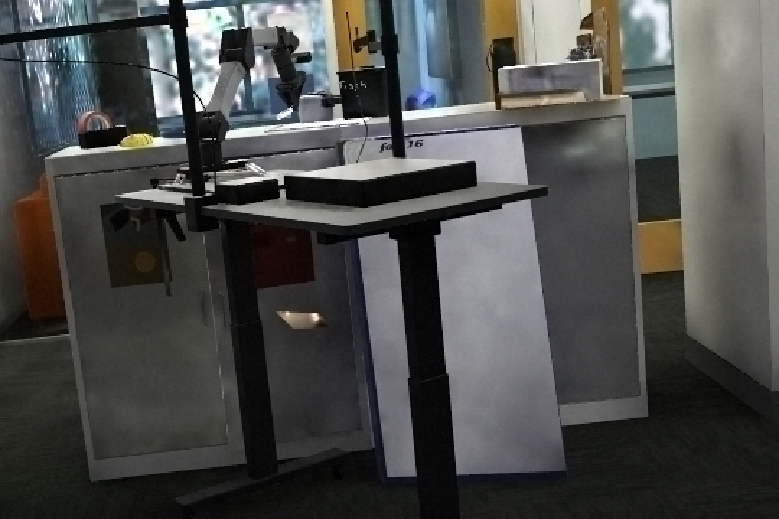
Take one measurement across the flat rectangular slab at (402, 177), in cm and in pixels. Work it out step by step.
Physical size ~ 44.9 cm
Edges: (285, 197), (475, 166)
Apparent size = sqrt((475 - 285)**2 + (197 - 166)**2) = 193 px
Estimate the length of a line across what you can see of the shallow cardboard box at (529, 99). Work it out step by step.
Physical size ~ 27.2 cm
Edges: (495, 102), (583, 95)
Apparent size = sqrt((583 - 495)**2 + (102 - 95)**2) = 88 px
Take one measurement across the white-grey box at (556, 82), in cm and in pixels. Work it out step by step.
Physical size ~ 31.5 cm
Edges: (499, 88), (602, 78)
Apparent size = sqrt((602 - 499)**2 + (88 - 78)**2) = 103 px
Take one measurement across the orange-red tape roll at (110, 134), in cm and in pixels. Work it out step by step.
Physical size ~ 15.5 cm
Edges: (79, 132), (125, 125)
Apparent size = sqrt((125 - 79)**2 + (132 - 125)**2) = 47 px
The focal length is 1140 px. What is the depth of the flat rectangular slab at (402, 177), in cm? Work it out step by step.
Depth = focal length * physical size / apparent size = 1140 * 44.9 / 193 = 265.2 cm
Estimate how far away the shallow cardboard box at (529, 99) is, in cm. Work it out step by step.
Depth = focal length * physical size / apparent size = 1140 * 27.2 / 88 = 352.4 cm
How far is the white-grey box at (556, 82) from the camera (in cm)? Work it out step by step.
Depth = focal length * physical size / apparent size = 1140 * 31.5 / 103 = 348.6 cm
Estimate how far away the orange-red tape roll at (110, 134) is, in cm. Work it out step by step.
Depth = focal length * physical size / apparent size = 1140 * 15.5 / 47 = 376.0 cm
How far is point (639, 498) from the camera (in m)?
3.12
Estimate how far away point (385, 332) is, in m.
3.41
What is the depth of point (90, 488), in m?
3.63
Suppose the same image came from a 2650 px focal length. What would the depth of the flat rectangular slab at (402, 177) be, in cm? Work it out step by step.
Depth = focal length * physical size / apparent size = 2650 * 44.9 / 193 = 616.5 cm
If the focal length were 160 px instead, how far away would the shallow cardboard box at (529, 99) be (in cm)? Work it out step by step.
Depth = focal length * physical size / apparent size = 160 * 27.2 / 88 = 49.5 cm
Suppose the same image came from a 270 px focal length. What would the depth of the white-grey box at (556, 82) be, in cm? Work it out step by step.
Depth = focal length * physical size / apparent size = 270 * 31.5 / 103 = 82.6 cm
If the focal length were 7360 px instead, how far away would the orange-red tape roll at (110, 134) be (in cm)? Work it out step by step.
Depth = focal length * physical size / apparent size = 7360 * 15.5 / 47 = 2427.2 cm
